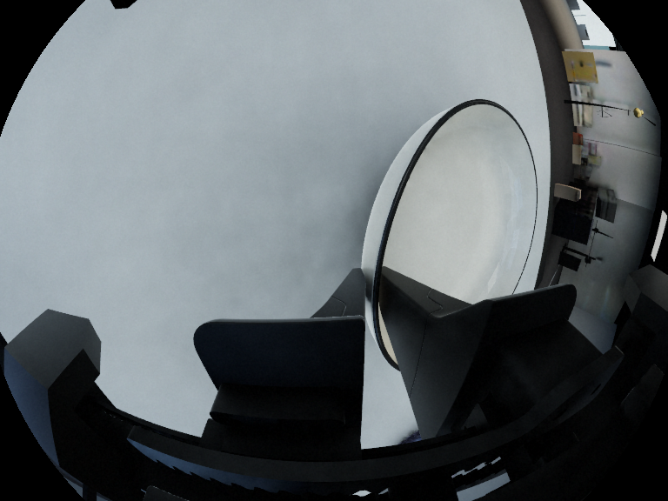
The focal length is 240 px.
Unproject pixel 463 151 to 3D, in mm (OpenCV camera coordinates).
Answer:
(83, -64, 132)

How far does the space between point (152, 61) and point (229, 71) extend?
1.66 inches

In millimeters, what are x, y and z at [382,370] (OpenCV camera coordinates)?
(48, 120, 220)

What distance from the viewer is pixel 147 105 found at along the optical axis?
77mm

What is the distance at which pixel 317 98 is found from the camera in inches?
4.57

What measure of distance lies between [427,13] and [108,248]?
28.1cm

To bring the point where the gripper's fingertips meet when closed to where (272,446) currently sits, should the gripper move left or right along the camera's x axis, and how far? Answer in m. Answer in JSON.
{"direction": "left", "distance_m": 0.025}

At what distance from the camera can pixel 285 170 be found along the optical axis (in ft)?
0.40

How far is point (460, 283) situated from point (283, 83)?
0.18 m

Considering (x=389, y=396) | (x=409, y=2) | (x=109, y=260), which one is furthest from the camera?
(x=389, y=396)

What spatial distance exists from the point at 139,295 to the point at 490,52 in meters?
0.39

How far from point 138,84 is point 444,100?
20.9 centimetres

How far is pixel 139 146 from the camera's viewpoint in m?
0.08

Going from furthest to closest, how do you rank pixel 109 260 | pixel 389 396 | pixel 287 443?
pixel 389 396
pixel 109 260
pixel 287 443

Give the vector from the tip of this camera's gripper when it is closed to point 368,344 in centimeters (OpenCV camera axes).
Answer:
(1.5, 6.7, 8.6)

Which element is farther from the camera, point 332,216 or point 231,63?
point 332,216

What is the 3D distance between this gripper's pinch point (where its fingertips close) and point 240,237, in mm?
67

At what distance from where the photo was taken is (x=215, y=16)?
7.3 centimetres

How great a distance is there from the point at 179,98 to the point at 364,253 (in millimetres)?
115

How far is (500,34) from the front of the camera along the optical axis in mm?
174

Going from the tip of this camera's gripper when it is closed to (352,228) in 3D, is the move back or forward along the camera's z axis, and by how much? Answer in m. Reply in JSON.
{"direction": "forward", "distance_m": 0.044}

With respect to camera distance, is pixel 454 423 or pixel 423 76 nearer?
pixel 454 423

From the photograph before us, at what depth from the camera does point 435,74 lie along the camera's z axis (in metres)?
0.15

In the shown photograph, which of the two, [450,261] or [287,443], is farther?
[450,261]

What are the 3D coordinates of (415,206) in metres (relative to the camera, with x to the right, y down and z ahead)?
(0.045, -0.024, 0.127)

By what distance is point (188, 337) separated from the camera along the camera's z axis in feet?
0.39

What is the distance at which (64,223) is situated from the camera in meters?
0.07
